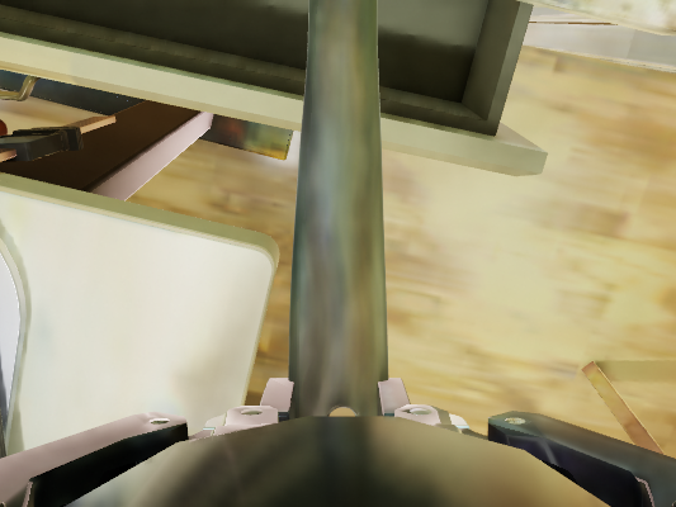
What distance is the surface at [354, 117] from the camera at? (in cm) -> Approx. 18.6 cm.
Distance of the surface at [151, 317] relative to the surface at [478, 171]? (in cm) -> Approx. 95.5 cm.
Which one is closer up, the surface at [642, 198] or the surface at [174, 321]? -> The surface at [174, 321].
When you look at this picture and think about how far things are from the camera, which would you say is nearer, the surface at [85, 384] or the surface at [478, 171]? -> The surface at [85, 384].
Distance, the surface at [438, 403] to the surface at [354, 117]? (in cm) -> Approx. 130.2 cm.
Determine whether the surface at [438, 403] is positioned at a distance of less than 200 cm from the camera. Yes or no? -> Yes.
From this vantage point, how far off is the surface at [151, 317]? (in cm) -> Approx. 39.8 cm.
Give me the direct distance from the surface at [642, 198] to the surface at [85, 384]. (in cm) -> Approx. 114.2 cm.
